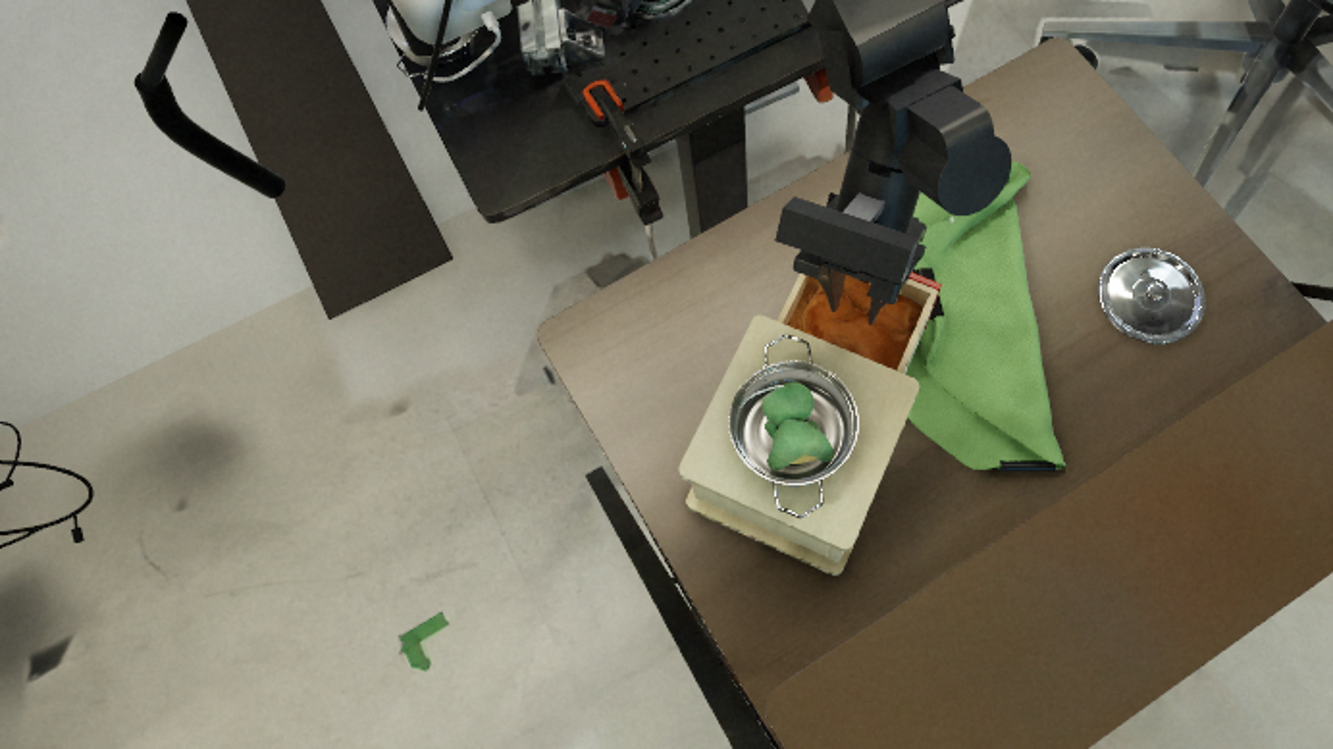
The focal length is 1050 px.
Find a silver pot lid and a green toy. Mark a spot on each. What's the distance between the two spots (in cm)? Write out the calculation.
Silver pot lid: at (1152, 280), depth ≈ 99.0 cm
Green toy: at (798, 403), depth ≈ 80.3 cm
Offset across the image ≈ 35.9 cm
Depth offset = 99.0 − 80.3 = 18.7 cm
Total distance = √(offset across the image² + depth offset²) = √(35.9² + 18.7²) = 40.5 cm
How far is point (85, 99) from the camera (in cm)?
198.2
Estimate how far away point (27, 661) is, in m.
1.577
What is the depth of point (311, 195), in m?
1.874
